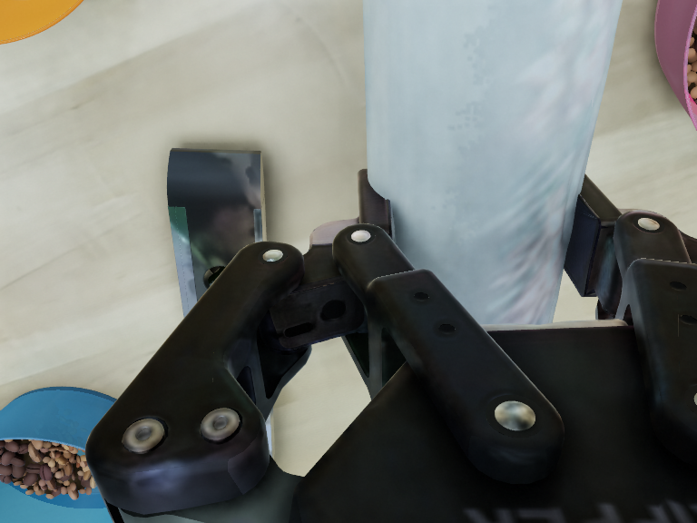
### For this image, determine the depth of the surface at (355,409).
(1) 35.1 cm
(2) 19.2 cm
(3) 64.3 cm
(1) 35.1 cm

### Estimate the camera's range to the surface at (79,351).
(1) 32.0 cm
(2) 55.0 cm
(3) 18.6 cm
(1) 32.0 cm

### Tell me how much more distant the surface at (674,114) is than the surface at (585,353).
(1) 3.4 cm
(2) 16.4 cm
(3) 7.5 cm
(2) 16.4 cm

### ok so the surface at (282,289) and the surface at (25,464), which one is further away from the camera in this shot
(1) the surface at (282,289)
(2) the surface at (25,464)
(2) the surface at (25,464)

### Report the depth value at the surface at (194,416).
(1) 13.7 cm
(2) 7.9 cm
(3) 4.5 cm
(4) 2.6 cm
(2) 7.9 cm

